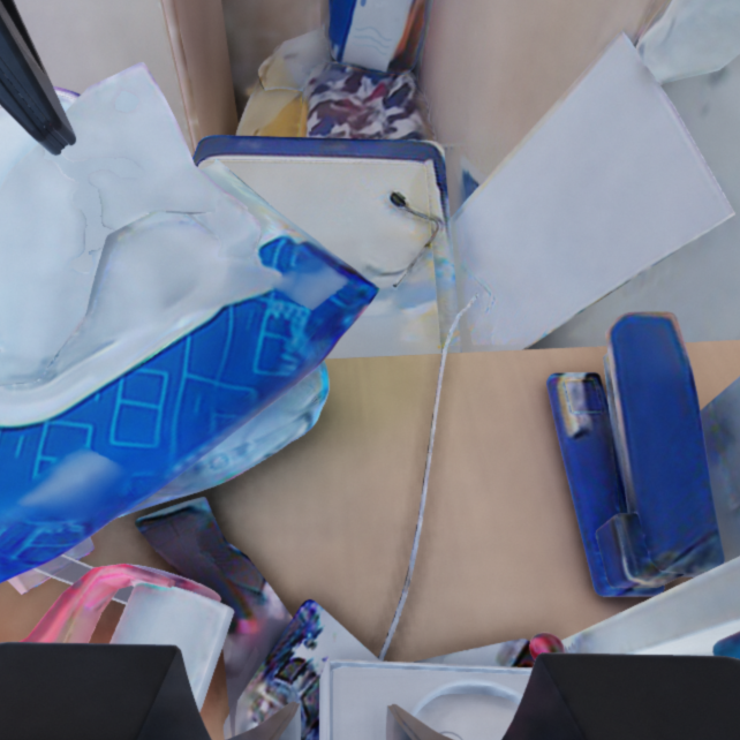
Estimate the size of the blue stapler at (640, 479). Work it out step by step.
Actual size ≈ 12.5 cm
Edge pixels: (608, 326), (664, 588)
Size in pixels = √((664 − 608)² + (588 − 326)²) = 268 px
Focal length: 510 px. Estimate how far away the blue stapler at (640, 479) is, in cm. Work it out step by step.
Distance from the camera = focal length × actual size / size in pixels = 510 × 12.5 / 268 = 23.8 cm
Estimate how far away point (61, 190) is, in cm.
18.6
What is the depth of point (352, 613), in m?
0.229
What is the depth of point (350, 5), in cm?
95.3
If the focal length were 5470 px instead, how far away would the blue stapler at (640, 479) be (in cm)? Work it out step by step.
Distance from the camera = focal length × actual size / size in pixels = 5470 × 12.5 / 268 = 255.1 cm
